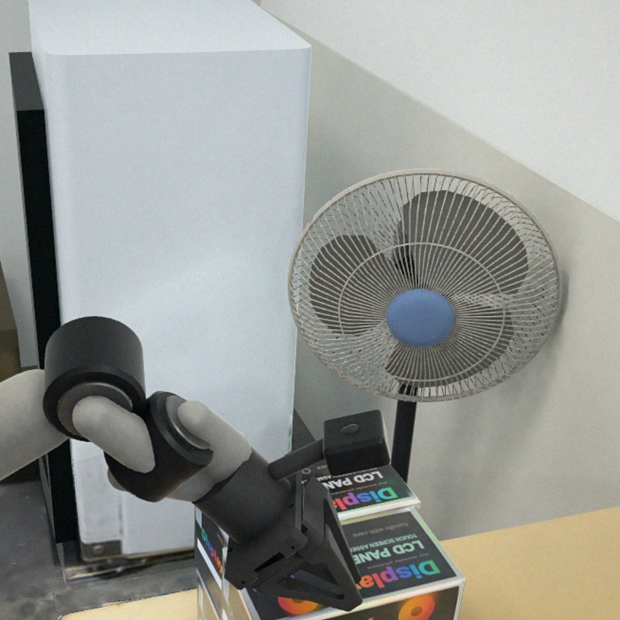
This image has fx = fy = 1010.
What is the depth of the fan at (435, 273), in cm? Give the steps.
True size ~ 40.0 cm
Opposite edges: (335, 373), (514, 196)
Apparent size = sqrt((514 - 335)**2 + (373 - 196)**2) = 252 px
Depth = focal length * true size / apparent size = 1010 * 40.0 / 252 = 160.3 cm
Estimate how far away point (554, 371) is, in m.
1.62
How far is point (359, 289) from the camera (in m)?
1.61
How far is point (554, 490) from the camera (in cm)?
166.8
